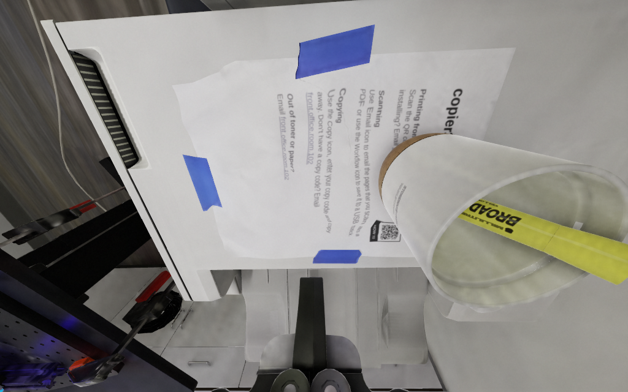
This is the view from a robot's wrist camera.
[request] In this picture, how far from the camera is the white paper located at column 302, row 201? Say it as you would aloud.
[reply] twenty-one centimetres
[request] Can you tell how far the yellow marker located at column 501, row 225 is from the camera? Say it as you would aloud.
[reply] eleven centimetres
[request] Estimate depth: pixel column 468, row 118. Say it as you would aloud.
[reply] seventeen centimetres
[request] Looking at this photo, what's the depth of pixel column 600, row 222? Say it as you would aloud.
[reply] nine centimetres
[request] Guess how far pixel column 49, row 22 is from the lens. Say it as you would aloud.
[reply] fifteen centimetres
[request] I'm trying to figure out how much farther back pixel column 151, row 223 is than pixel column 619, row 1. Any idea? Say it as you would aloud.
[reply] ten centimetres
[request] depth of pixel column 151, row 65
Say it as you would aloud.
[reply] sixteen centimetres
